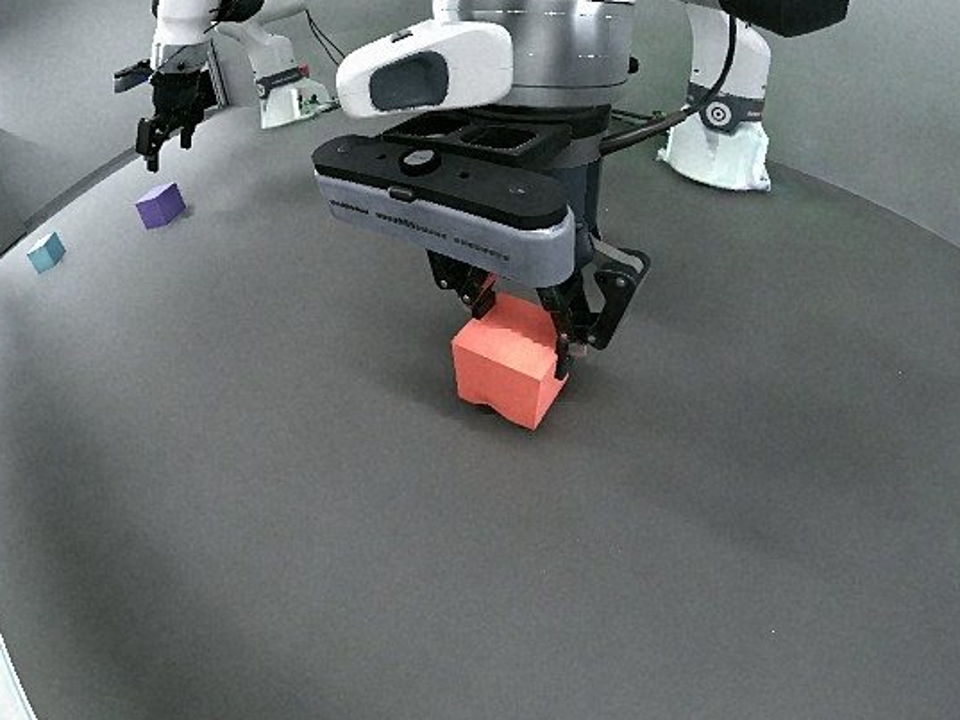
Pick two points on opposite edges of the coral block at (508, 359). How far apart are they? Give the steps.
Actual span ~ 7.9 cm
Edge pixels: (488, 405), (535, 303)
Span in the image = sqrt((535 - 488)**2 + (405 - 303)**2) = 112 px
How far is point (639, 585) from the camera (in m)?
0.258
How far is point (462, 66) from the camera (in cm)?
14.3
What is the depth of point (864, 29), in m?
0.414
